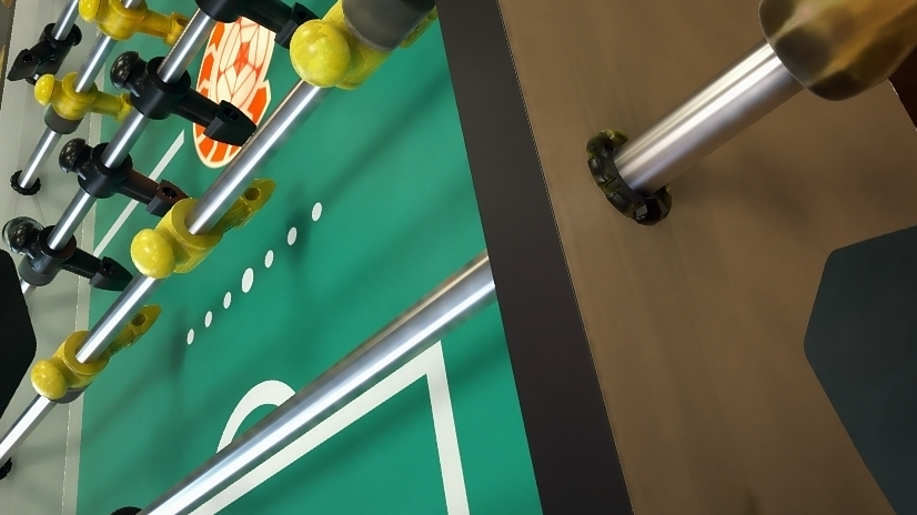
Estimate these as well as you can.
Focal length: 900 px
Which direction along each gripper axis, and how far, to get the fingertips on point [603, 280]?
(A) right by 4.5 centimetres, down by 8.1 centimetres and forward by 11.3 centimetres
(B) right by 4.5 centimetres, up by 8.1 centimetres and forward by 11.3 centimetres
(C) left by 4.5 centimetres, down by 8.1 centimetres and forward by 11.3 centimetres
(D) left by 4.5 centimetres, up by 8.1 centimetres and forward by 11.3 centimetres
A

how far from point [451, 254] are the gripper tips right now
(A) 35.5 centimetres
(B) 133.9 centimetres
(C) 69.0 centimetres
A

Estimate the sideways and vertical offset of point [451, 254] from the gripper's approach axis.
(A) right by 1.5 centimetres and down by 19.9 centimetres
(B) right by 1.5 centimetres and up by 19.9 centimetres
A

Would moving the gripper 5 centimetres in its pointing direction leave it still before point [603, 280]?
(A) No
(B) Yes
B

